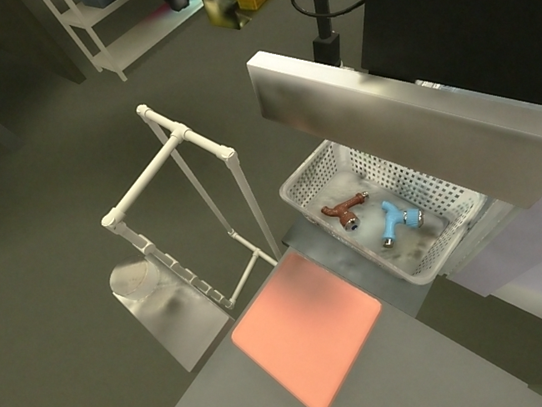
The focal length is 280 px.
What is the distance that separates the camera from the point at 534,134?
0.685 ft

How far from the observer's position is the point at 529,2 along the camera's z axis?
0.600 feet

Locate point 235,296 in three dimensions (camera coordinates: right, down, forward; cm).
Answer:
(-17.4, 46.0, 136.3)

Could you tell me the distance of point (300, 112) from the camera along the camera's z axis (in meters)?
0.347

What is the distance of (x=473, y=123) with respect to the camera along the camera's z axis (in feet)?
0.752

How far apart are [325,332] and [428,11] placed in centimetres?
37.7

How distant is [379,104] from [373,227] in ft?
1.310

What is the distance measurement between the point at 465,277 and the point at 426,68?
0.480 metres

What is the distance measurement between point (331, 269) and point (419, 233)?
0.200 meters

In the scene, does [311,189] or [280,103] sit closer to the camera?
[280,103]

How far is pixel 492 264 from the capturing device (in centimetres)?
48.2

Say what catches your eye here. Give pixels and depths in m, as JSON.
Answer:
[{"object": "salmon-orange square slab", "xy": [303, 339], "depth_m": 0.397}, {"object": "sky blue tap", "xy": [407, 217], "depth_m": 0.578}, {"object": "white basket", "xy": [415, 248], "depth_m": 0.575}, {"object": "brown tap", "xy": [347, 219], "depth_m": 0.600}]

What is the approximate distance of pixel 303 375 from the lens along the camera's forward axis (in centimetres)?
37.3

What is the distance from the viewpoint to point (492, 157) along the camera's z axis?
0.791 ft

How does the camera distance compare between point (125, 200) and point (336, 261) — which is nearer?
point (336, 261)

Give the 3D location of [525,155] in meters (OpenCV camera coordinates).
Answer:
(0.201, -0.037, 0.223)

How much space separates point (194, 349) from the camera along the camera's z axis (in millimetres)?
527

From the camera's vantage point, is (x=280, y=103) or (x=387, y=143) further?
(x=280, y=103)
